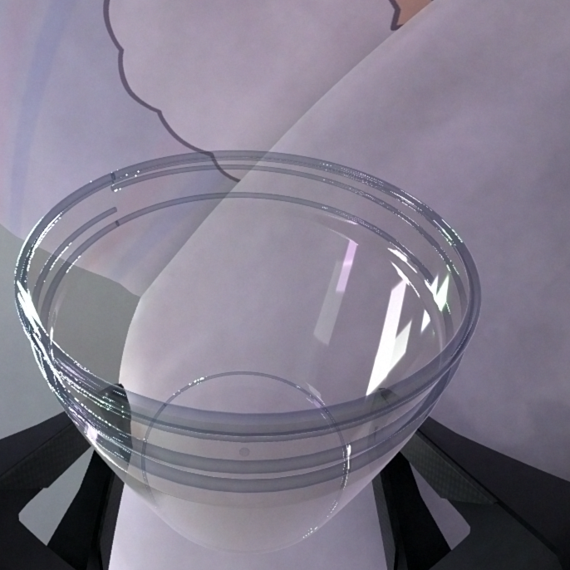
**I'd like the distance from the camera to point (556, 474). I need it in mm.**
67 mm

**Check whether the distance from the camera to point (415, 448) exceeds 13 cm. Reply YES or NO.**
NO

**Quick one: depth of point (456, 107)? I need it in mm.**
170 mm

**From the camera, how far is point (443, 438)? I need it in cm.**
6.3 cm

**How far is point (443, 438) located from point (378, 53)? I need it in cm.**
34.5 cm

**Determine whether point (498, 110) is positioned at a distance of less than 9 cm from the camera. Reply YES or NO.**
NO

